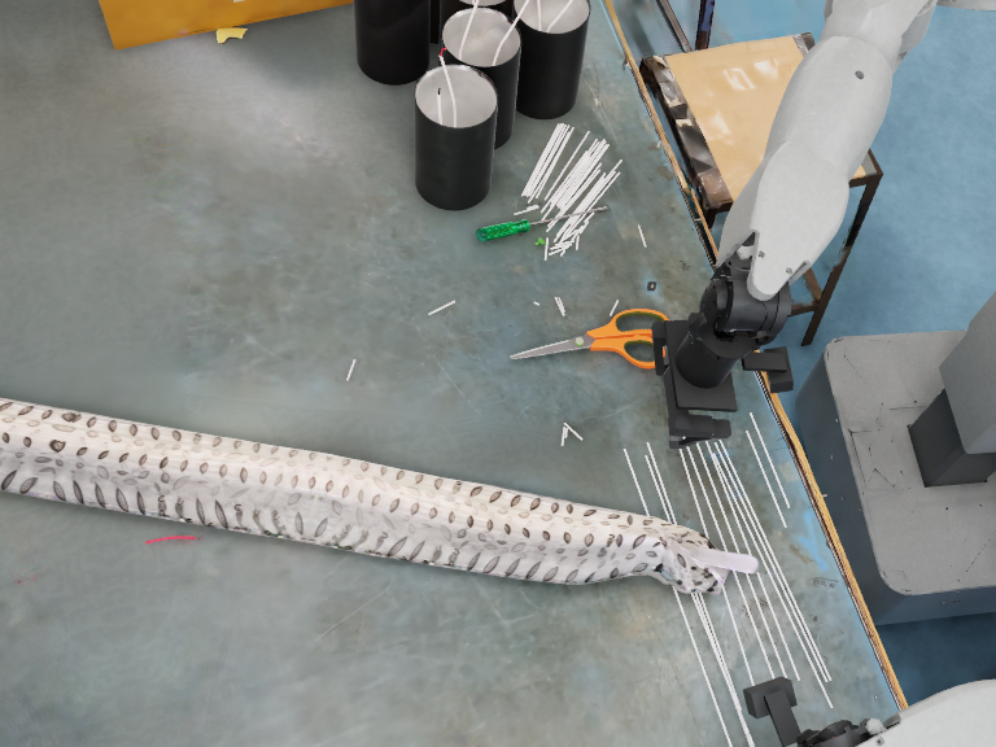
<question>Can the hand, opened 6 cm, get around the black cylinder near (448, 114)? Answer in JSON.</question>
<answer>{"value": false}</answer>
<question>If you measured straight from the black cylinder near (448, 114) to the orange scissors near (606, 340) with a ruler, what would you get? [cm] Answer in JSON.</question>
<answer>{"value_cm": 34}</answer>
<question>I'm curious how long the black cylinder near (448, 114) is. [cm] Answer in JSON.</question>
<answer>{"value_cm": 18}</answer>
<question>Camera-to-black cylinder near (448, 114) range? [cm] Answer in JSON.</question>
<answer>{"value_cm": 141}</answer>
